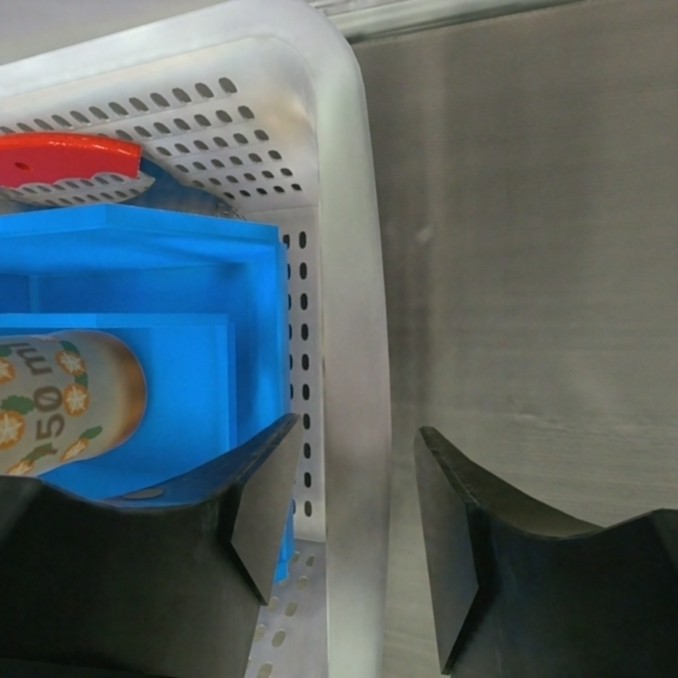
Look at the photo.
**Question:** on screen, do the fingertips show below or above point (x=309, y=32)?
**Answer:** below

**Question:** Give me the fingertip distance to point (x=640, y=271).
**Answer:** 6.0 inches

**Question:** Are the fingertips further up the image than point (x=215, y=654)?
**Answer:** yes

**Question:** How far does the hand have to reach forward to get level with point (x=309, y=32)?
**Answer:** 2.5 inches

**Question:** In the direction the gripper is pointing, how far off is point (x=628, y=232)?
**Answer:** 3.8 inches

